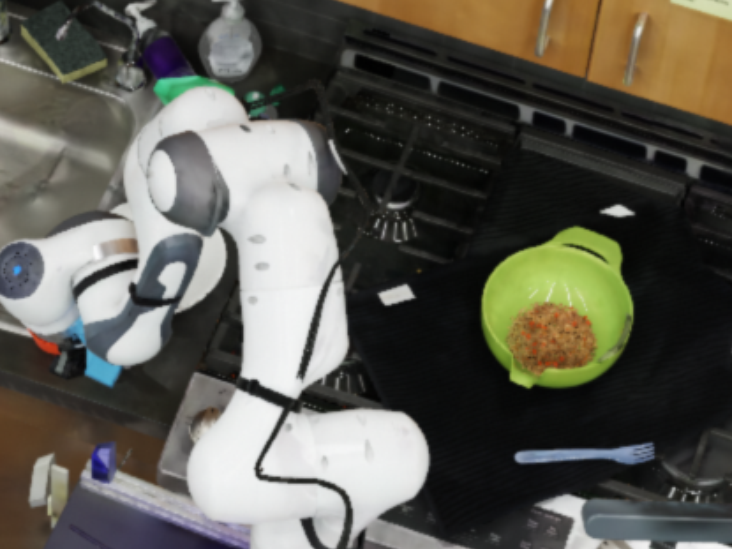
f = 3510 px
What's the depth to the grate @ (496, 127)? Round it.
454 cm

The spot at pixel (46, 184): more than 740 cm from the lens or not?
No

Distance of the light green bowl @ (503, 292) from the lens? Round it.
435 cm

